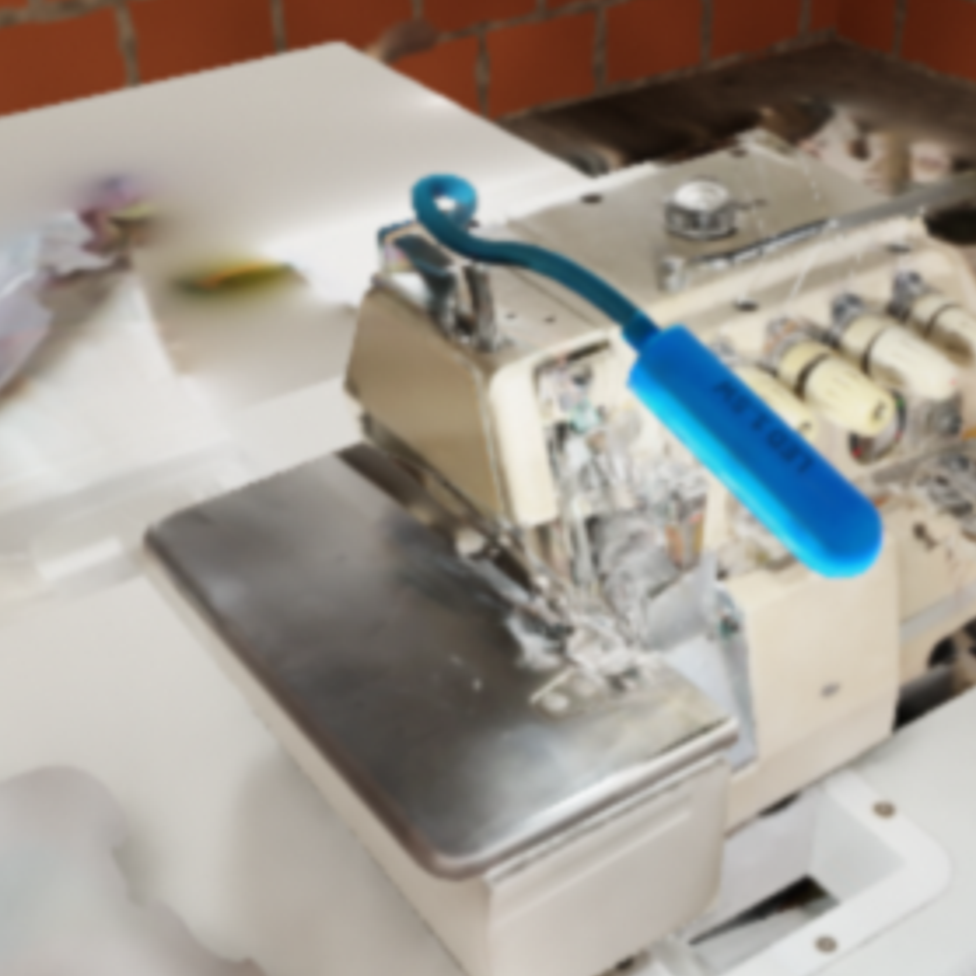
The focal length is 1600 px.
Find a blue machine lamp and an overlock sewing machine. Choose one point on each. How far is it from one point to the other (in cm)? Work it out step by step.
Blue machine lamp: at (795, 491), depth ≈ 40.9 cm
Overlock sewing machine: at (383, 638), depth ≈ 54.2 cm
Gap across the image ≈ 12.8 cm
Depth gap = 54.2 - 40.9 = 13.3 cm
Straight-line distance = √(gap across the image² + depth gap²) = √(12.8² + 13.3²) = 18.5 cm
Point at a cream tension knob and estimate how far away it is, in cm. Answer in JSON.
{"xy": [865, 418], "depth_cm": 50.1}
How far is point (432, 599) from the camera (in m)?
0.559
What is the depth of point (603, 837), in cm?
48.6
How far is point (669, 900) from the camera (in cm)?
52.4
